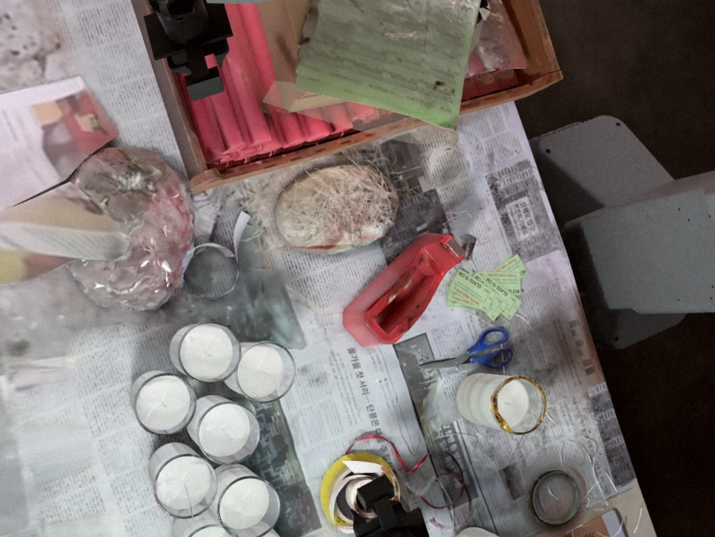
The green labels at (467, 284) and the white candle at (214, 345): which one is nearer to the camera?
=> white candle
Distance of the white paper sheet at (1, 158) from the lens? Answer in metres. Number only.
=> 1.3
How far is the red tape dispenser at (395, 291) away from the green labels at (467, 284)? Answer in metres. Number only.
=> 0.2
